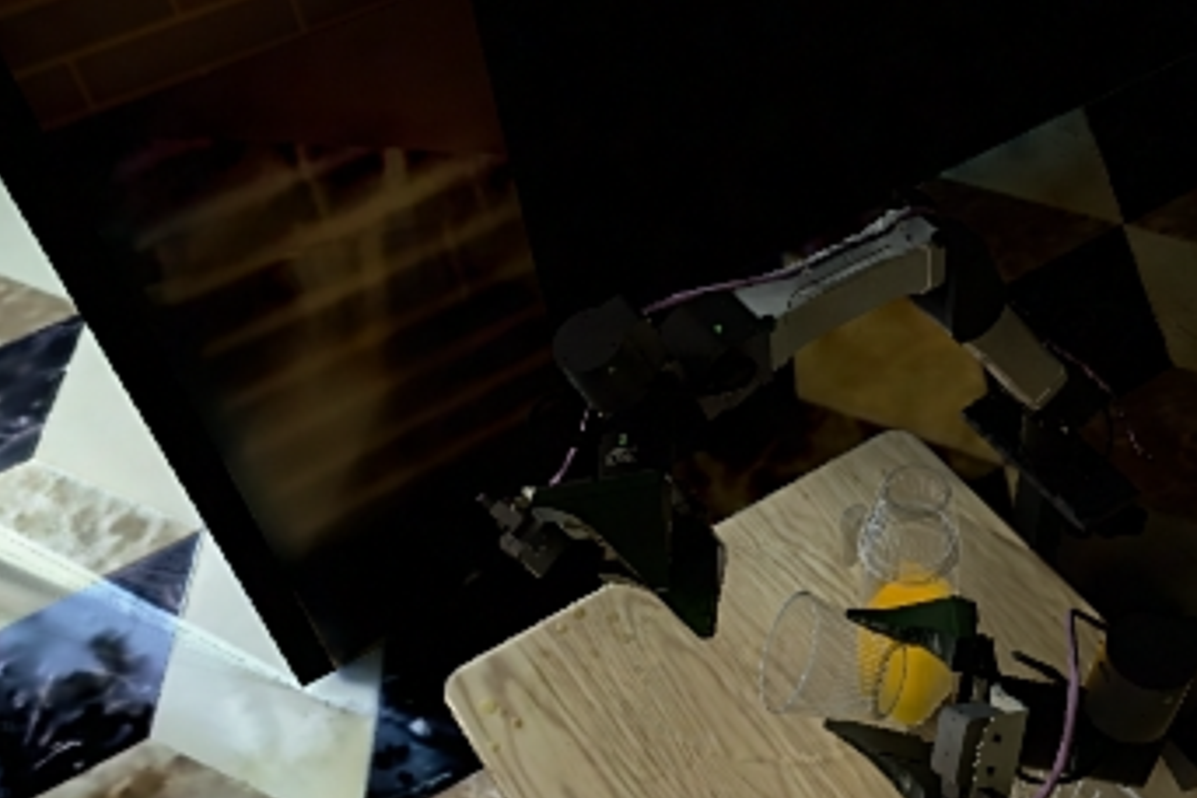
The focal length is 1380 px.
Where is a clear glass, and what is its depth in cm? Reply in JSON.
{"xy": [810, 663], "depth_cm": 91.7}
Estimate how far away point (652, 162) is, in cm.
256.3
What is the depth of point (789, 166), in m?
2.78
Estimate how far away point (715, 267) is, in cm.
283.8
